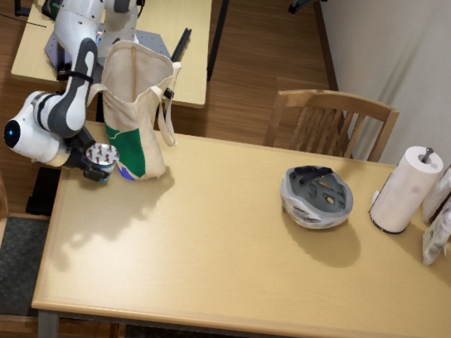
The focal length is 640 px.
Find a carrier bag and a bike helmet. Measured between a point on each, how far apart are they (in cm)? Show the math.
Carrier bag: pixel (129, 92), depth ≈ 215.7 cm
Bike helmet: pixel (301, 194), depth ≈ 211.2 cm
Difference across the image ≈ 66.2 cm
Depth difference = 215.7 − 211.2 = 4.5 cm
Straight-line distance = √(difference across the image² + depth difference²) = √(66.2² + 4.5²) = 66.4 cm
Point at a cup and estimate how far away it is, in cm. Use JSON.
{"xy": [100, 151], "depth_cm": 188.9}
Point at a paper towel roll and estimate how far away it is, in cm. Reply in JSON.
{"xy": [406, 181], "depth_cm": 196.0}
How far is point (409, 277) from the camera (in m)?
1.989
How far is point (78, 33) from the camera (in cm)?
164.7
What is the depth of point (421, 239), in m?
2.115
